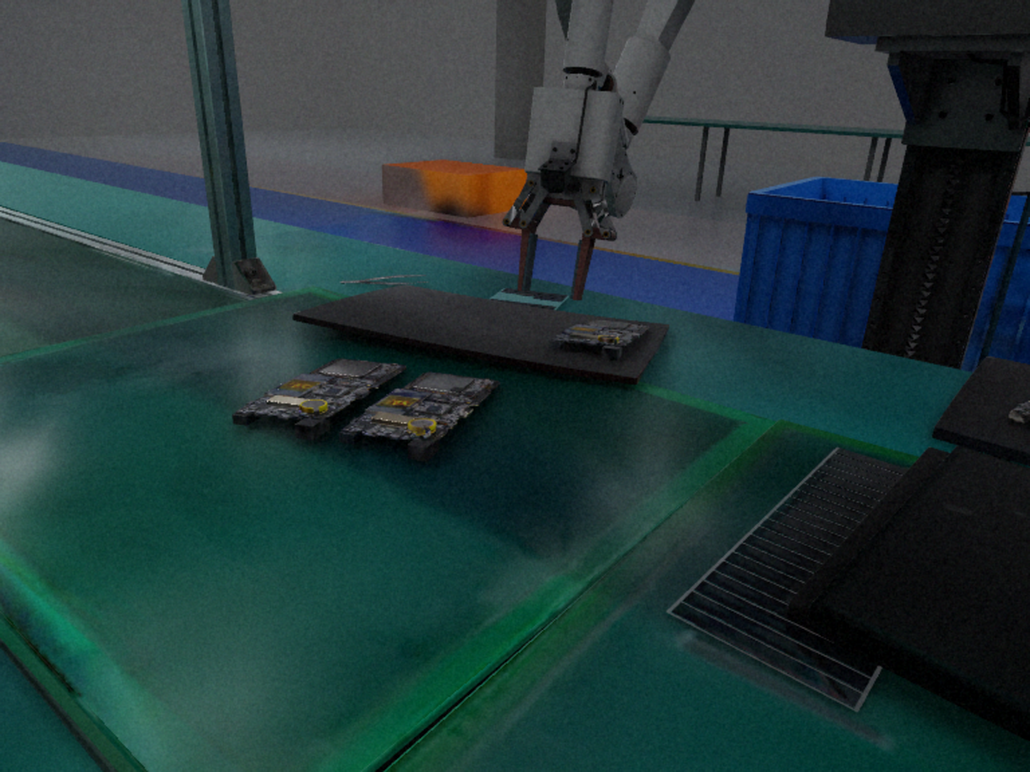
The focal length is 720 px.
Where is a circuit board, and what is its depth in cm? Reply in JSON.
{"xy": [574, 334], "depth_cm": 72.4}
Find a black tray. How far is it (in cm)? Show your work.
Location: (533, 335)
Endpoints: (320, 304), (655, 355)
Apparent size = sqrt((655 - 320)^2 + (355 - 304)^2) = 339 px
Physical size ≈ 35.4 cm
Depth = focal length * physical size / apparent size = 720 * 35.4 / 339 = 75.2 cm
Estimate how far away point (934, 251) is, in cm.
105.2
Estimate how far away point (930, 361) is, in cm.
112.5
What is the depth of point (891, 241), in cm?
108.1
